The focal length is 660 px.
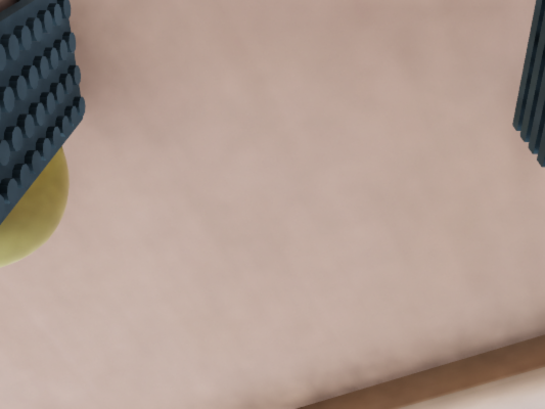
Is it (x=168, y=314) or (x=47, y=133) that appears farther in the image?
(x=168, y=314)

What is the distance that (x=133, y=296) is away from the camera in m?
0.226

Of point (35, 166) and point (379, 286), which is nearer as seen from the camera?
point (35, 166)

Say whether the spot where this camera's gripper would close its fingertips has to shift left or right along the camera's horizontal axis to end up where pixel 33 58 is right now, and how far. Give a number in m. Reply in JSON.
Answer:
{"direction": "left", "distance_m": 0.036}

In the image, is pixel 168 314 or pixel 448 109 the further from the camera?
pixel 168 314

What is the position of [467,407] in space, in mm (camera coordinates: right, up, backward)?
(64, -67, -220)

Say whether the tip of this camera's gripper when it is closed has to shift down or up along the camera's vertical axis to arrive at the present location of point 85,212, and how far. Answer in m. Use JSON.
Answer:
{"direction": "down", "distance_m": 0.029}

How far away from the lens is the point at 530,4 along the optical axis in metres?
0.175

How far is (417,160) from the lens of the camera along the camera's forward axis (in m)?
0.196

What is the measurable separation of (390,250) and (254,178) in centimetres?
4.9

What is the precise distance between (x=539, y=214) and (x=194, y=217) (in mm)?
106

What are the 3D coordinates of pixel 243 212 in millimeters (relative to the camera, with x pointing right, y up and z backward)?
(-9, -2, -208)

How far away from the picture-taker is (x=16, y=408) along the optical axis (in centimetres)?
25.4

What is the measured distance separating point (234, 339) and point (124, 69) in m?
0.101

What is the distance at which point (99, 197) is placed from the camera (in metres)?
0.209

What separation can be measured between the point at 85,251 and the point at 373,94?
0.351 ft

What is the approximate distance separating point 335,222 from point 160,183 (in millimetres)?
56

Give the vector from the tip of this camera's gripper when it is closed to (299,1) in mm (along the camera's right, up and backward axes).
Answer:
(3, 28, -70)

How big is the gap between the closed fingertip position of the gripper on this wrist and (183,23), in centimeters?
8.3

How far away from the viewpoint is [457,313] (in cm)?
22.0

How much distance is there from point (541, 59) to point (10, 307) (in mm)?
198

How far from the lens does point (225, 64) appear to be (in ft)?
0.613

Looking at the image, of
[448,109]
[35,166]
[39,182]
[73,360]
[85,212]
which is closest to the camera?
[35,166]

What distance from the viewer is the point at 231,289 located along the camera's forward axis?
0.222 meters

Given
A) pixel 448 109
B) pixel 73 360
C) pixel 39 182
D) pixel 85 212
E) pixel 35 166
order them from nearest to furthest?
pixel 35 166, pixel 39 182, pixel 448 109, pixel 85 212, pixel 73 360

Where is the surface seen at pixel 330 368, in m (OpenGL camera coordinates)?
(0.021, -0.058, -0.234)

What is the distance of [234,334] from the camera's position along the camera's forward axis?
230mm
